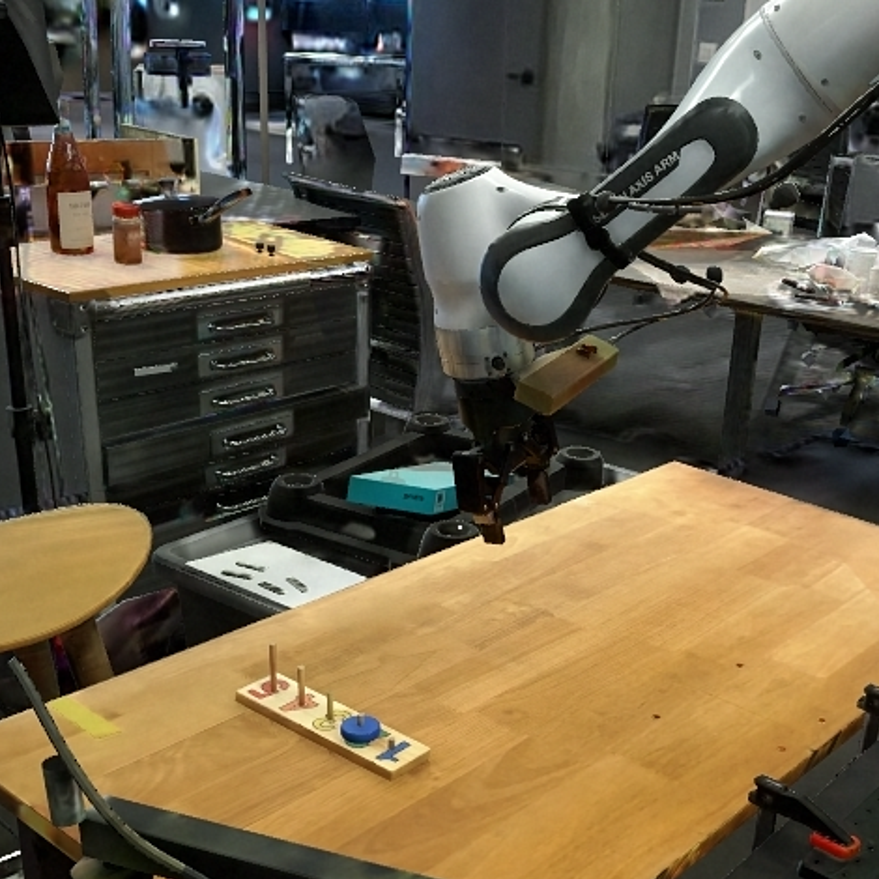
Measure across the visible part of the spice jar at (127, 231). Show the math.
Physical size: about 11.5 cm
Endpoints: (127, 201), (127, 265)
Apparent size = 265 - 201 = 64 px
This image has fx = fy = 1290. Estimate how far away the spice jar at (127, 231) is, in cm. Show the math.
Distance = focal length * physical size / apparent size = 1290 * 11.5 / 64 = 231.8 cm
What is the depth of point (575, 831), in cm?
113.8
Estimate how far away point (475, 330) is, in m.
1.162
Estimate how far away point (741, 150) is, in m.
1.000
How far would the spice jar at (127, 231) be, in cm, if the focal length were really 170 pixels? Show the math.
Distance = focal length * physical size / apparent size = 170 * 11.5 / 64 = 30.5 cm
